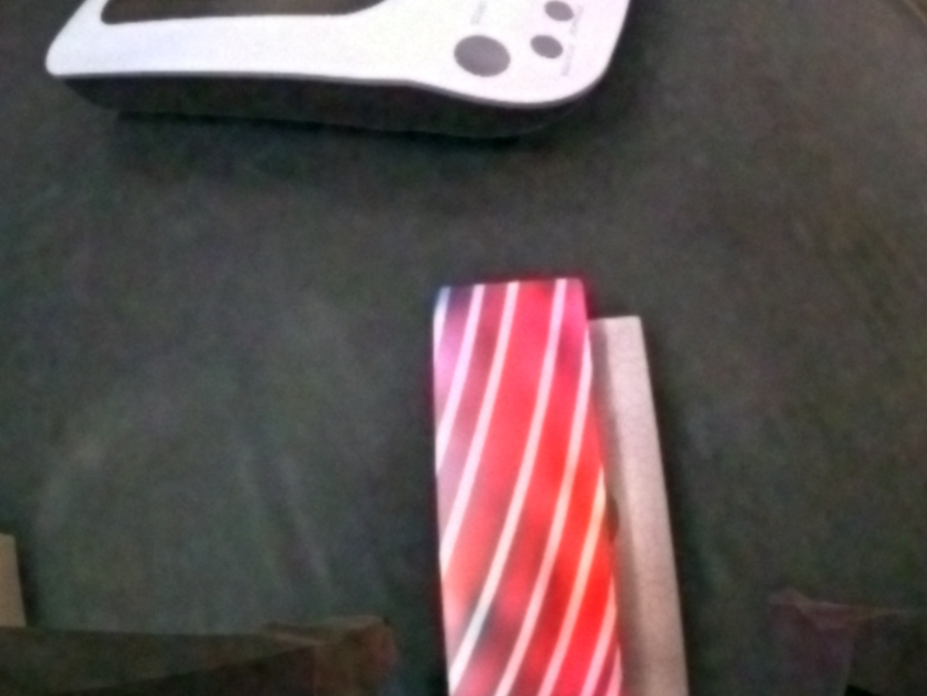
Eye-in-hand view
In the tool frame, the up-or-down offset from the tool line to the surface at (587, 81) is 108 mm up.
The in-plane displacement between the gripper axis and the surface at (399, 652) amounts to 35 mm to the left and 15 mm down.
The side-to-side move that centers the gripper on the surface at (587, 81) is 5 mm to the right.
